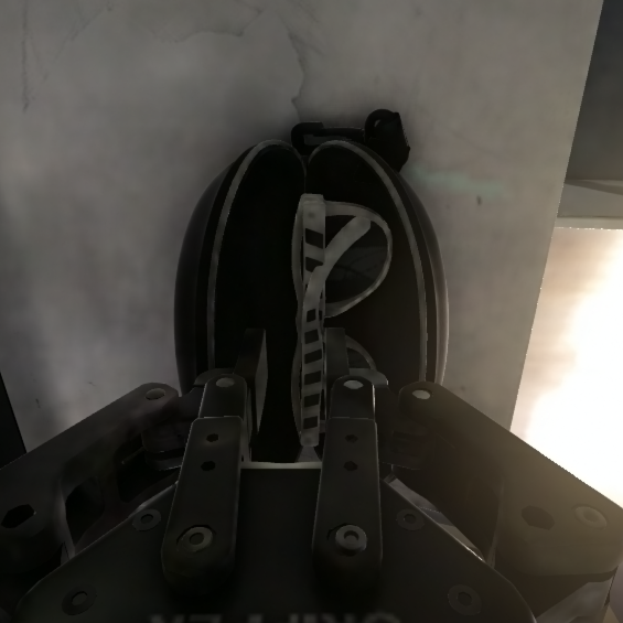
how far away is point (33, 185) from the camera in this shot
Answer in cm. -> Estimated at 22.8 centimetres.
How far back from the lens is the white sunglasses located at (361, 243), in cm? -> 19.7 centimetres from the camera.
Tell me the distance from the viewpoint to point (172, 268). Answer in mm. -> It's roughly 236 millimetres from the lens.
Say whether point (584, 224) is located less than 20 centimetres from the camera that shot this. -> No.
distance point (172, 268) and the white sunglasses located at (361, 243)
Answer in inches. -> It's about 4.0 inches.
